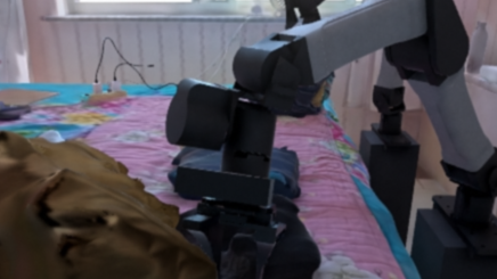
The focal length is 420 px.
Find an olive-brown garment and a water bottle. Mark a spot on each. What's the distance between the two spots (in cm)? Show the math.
Olive-brown garment: pixel (87, 246), depth ≈ 36.8 cm
Water bottle: pixel (478, 38), depth ≈ 182.6 cm
Offset across the image ≈ 126.3 cm
Depth offset = 182.6 - 36.8 = 145.8 cm
Straight-line distance = √(offset across the image² + depth offset²) = √(126.3² + 145.8²) = 192.9 cm
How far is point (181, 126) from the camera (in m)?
0.422
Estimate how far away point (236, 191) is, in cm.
38.6
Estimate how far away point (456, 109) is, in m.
0.618
